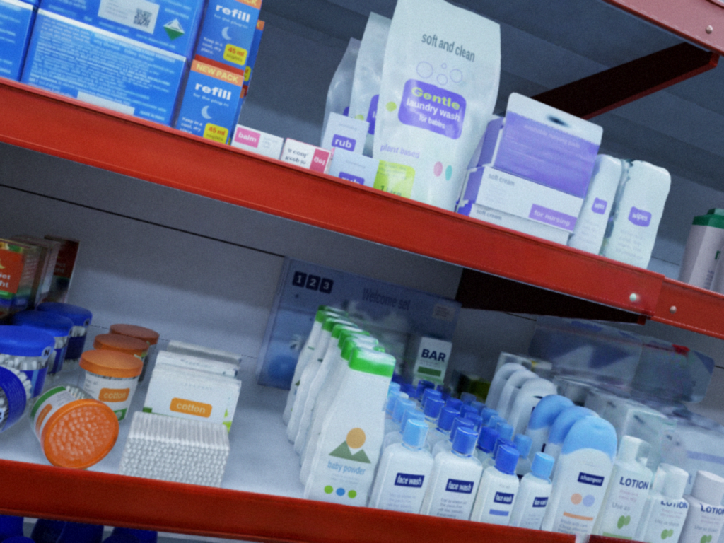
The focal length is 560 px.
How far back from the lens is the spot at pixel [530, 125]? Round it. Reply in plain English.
It's roughly 59 cm from the lens.

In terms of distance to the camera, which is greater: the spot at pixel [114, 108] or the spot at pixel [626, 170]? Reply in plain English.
The spot at pixel [626, 170] sits farther back.

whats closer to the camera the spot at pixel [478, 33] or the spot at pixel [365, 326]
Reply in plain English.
The spot at pixel [478, 33] is closer.

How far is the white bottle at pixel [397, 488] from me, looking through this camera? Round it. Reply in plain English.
The white bottle at pixel [397, 488] sits about 60 cm away.

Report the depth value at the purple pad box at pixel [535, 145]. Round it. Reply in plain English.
Close to 60 cm.

